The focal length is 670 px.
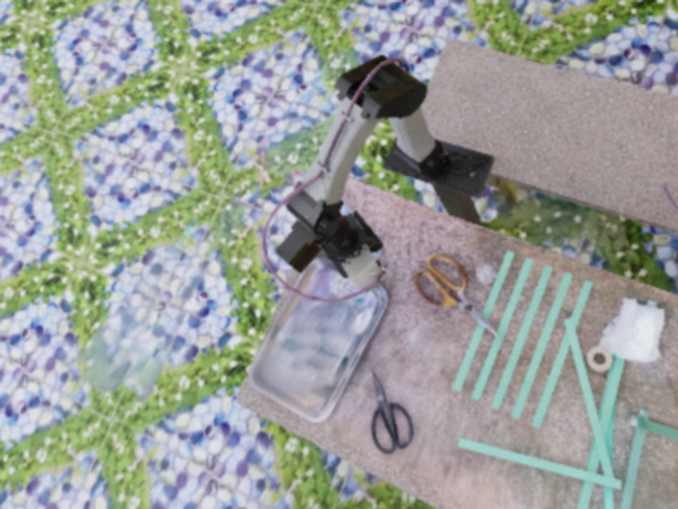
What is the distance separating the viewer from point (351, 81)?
101.1cm

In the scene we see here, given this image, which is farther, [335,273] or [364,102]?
[335,273]

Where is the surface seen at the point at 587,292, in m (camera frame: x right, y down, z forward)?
(0.478, 0.074, 1.263)

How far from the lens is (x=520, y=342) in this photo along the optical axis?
1.28 metres

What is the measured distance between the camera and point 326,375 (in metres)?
1.39

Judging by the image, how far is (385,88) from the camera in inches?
39.69

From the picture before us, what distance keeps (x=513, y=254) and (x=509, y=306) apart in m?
0.10

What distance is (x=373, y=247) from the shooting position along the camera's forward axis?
126.6 cm

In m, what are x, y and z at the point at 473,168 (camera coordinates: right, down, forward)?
(0.281, -0.179, 1.365)

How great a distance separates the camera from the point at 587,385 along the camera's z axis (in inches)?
48.22

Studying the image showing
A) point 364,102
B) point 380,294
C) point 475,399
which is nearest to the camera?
point 364,102

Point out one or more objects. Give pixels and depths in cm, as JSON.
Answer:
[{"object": "brown handled scissors", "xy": [471, 309], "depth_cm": 131.6}, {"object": "metal tray", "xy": [311, 366], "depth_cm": 140.4}]

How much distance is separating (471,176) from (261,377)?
1.976 feet

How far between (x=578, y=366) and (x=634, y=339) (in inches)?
4.44

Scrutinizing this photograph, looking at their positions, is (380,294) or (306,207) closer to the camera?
(306,207)

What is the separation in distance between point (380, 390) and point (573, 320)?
400 millimetres

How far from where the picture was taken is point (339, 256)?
4.021ft

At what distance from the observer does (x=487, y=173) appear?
1.37 m
